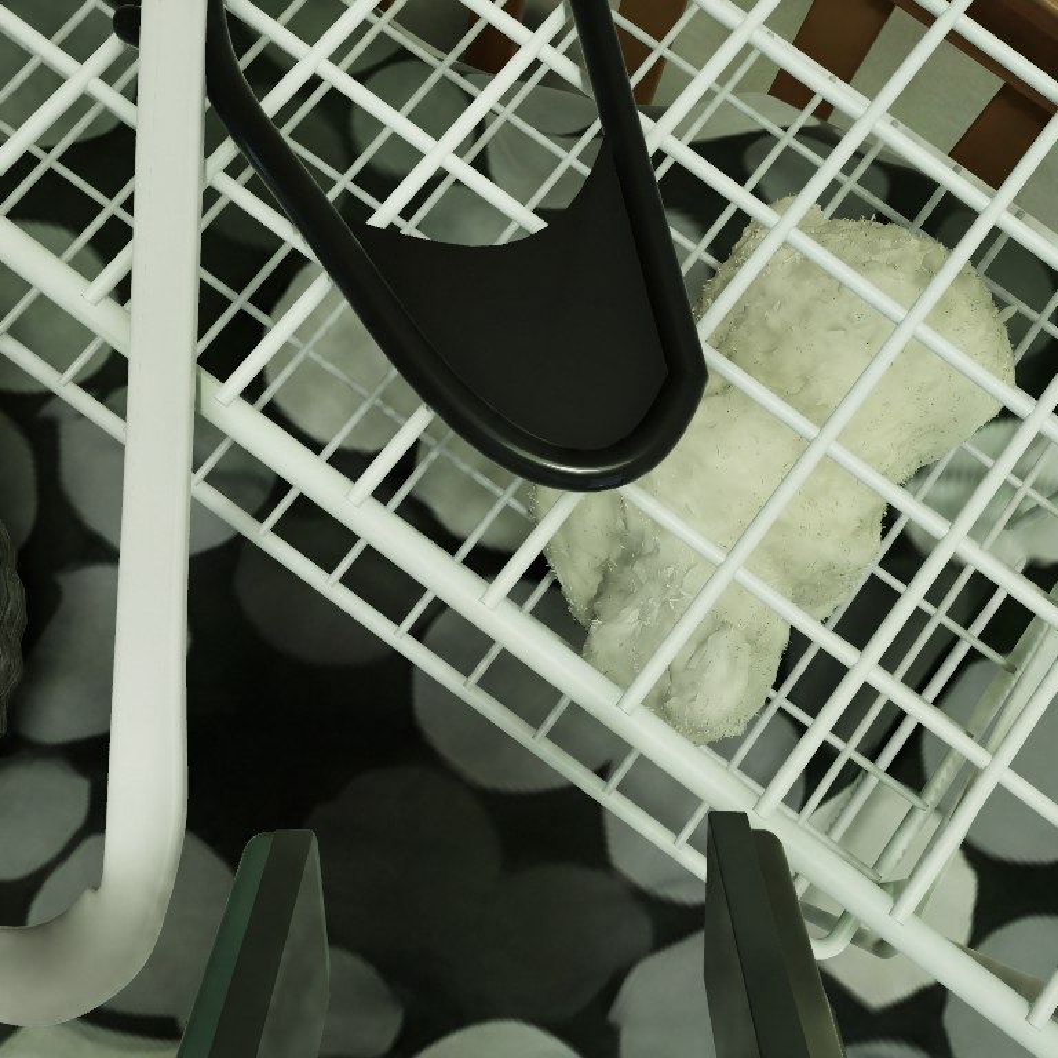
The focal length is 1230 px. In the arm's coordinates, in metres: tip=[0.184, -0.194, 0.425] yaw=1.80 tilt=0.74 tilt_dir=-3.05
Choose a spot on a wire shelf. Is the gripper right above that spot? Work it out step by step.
Wire shelf: at (1024, 995)
Where the gripper would land: (400, 877)
Offset right in the picture ≈ 0.125 m
Offset up in the picture ≈ -0.023 m
Picture right, in the arm's axes = (cos(yaw), sin(yaw)) = (cos(1.80), sin(1.80)) = (-0.227, 0.974)
Picture up, in the arm's axes = (-sin(yaw), cos(yaw)) = (-0.974, -0.227)
Move = offset right · picture right + offset up · picture up = 0.125 · (-0.227, 0.974) + (-0.023) · (-0.974, -0.227) = (-0.006, 0.127) m
New position = tip + move = (0.184, -0.194) + (-0.006, 0.127) = (0.178, -0.067) m
Length of the move = √((-0.006)² + 0.127²) = 0.127 m
Lined up (within 0.02 m)? 0.127 ≥ 0.02, so no
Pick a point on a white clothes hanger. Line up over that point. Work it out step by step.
White clothes hanger: at (53, 963)
Where the gripper would land: (400, 877)
Offset right in the picture ≈ -0.057 m
Offset up in the picture ≈ -0.010 m
Picture right, in the arm's axes = (cos(yaw), sin(yaw)) = (cos(1.80), sin(1.80)) = (-0.227, 0.974)
Picture up, in the arm's axes = (-sin(yaw), cos(yaw)) = (-0.974, -0.227)
Move = offset right · picture right + offset up · picture up = -0.057 · (-0.227, 0.974) + (-0.010) · (-0.974, -0.227) = (0.023, -0.053) m
New position = tip + move = (0.184, -0.194) + (0.023, -0.053) = (0.207, -0.247) m
Length of the move = √(0.023² + (-0.053)²) = 0.058 m
Lined up already (within 0.02 m)? 0.058 ≥ 0.02, so no
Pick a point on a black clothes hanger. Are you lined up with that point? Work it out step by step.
Black clothes hanger: at (608, 391)
Where the gripper would land: (400, 877)
Offset right in the picture ≈ 0.021 m
Offset up in the picture ≈ 0.075 m
Picture right, in the arm's axes = (cos(yaw), sin(yaw)) = (cos(1.80), sin(1.80)) = (-0.227, 0.974)
Picture up, in the arm's axes = (-sin(yaw), cos(yaw)) = (-0.974, -0.227)
Move = offset right · picture right + offset up · picture up = 0.021 · (-0.227, 0.974) + 0.075 · (-0.974, -0.227) = (-0.078, 0.003) m
New position = tip + move = (0.184, -0.194) + (-0.078, 0.003) = (0.106, -0.191) m
Length of the move = √((-0.078)² + 0.003²) = 0.078 m
Lined up (within 0.02 m)? 0.078 ≥ 0.02, so no
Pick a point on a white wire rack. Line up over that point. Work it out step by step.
White wire rack: at (226, 506)
Where the gripper would land: (400, 877)
Offset right in the picture ≈ -0.062 m
Offset up in the picture ≈ 0.113 m
Picture right, in the arm's axes = (cos(yaw), sin(yaw)) = (cos(1.80), sin(1.80)) = (-0.227, 0.974)
Picture up, in the arm's axes = (-sin(yaw), cos(yaw)) = (-0.974, -0.227)
Move = offset right · picture right + offset up · picture up = -0.062 · (-0.227, 0.974) + 0.113 · (-0.974, -0.227) = (-0.096, -0.086) m
New position = tip + move = (0.184, -0.194) + (-0.096, -0.086) = (0.088, -0.280) m
Length of the move = √((-0.096)² + (-0.086)²) = 0.129 m
Lined up already (within 0.02 m)? 0.129 ≥ 0.02, so no
